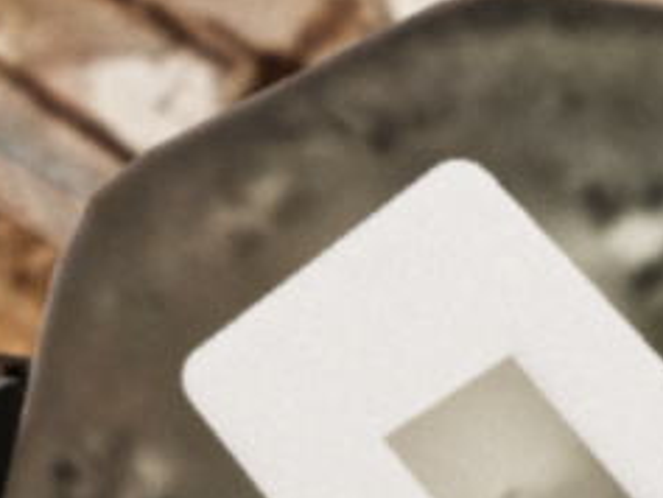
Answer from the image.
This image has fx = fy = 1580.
Would you say the point at (560, 93) sits under 200 mm away from the camera? True or false?
true
How far is the point at (647, 82) from me, looking through this camera in mm?
92 mm
How far is the point at (118, 269) from where the picture was taken in mm?
92 mm
Estimate the true distance between the point at (376, 337) and the point at (507, 85). [mm]
18 mm
